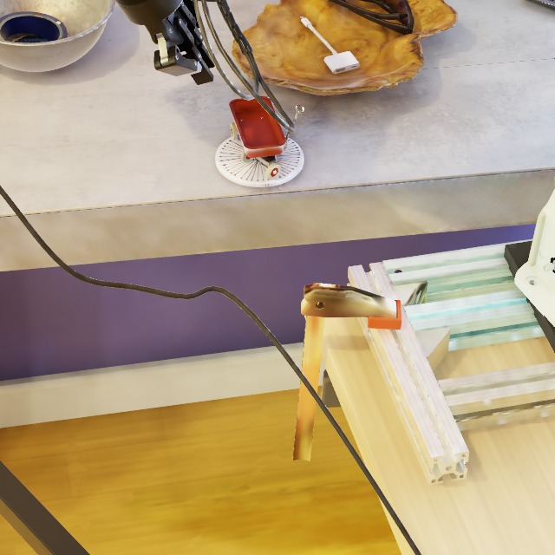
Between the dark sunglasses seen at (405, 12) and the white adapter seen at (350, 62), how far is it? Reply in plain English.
A string stretched from the white adapter seen at (350, 62) to the dark sunglasses seen at (405, 12) would measure 0.11m.
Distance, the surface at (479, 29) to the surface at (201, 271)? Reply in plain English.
The actual distance between the surface at (479, 29) and the surface at (201, 271) is close to 0.64m.
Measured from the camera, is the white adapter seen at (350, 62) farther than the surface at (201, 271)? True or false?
false
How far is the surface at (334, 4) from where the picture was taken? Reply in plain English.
The surface at (334, 4) sits 2.49m from the camera.
